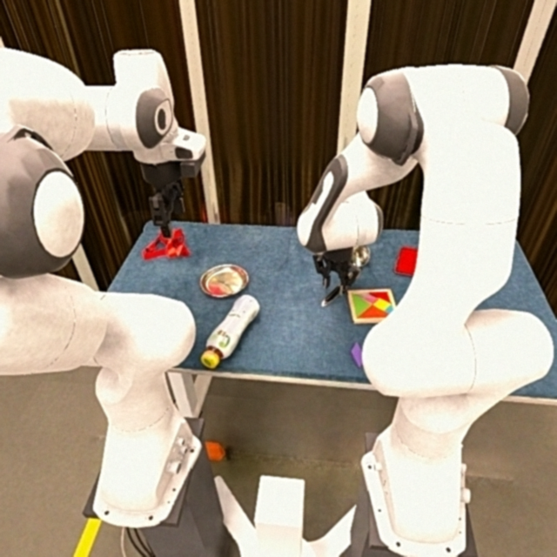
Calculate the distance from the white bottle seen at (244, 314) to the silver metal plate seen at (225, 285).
about 0.19 m
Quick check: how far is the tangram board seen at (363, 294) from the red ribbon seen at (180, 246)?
about 0.57 m
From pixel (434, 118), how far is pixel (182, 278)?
about 0.90 m
